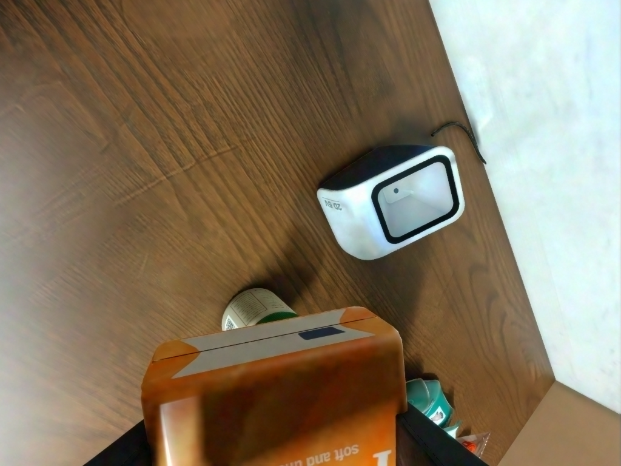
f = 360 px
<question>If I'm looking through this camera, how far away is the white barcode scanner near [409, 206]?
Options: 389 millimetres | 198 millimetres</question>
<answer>389 millimetres</answer>
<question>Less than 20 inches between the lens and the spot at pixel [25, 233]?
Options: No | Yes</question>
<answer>Yes</answer>
